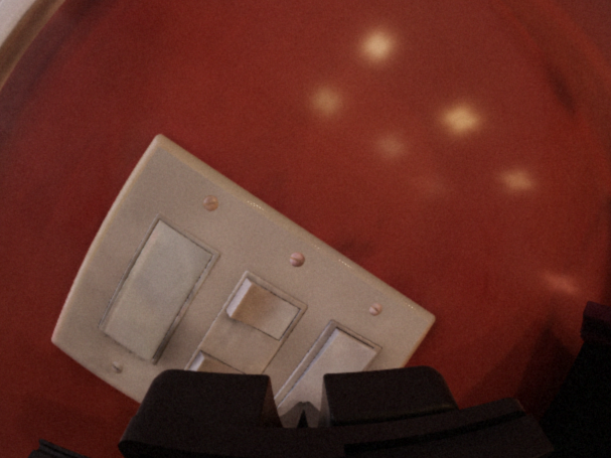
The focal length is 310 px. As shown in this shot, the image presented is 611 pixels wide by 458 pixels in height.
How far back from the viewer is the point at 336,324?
0.14 m

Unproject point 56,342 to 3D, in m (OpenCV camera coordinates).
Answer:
(-0.127, 0.059, 0.118)

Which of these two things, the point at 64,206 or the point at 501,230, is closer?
the point at 64,206

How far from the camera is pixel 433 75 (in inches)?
6.18

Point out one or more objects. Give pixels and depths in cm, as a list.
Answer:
- switch plate (225,231): 13.2 cm
- light switch (163,258): 12.7 cm

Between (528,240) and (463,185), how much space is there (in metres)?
0.07

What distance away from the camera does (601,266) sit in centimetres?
20.6

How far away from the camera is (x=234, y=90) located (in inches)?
5.40

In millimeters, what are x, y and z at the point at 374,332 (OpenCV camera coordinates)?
(35, 52, 149)

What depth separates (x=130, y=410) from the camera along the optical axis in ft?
0.44

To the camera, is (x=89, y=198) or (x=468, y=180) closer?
(x=89, y=198)

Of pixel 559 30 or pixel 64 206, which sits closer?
pixel 64 206

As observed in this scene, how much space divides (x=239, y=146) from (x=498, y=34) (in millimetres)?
200

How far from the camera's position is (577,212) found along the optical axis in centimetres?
19.1

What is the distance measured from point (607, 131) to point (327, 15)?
0.979 ft

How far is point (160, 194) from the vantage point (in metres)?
0.13

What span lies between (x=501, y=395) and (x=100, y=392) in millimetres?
271

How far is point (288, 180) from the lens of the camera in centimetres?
14.5
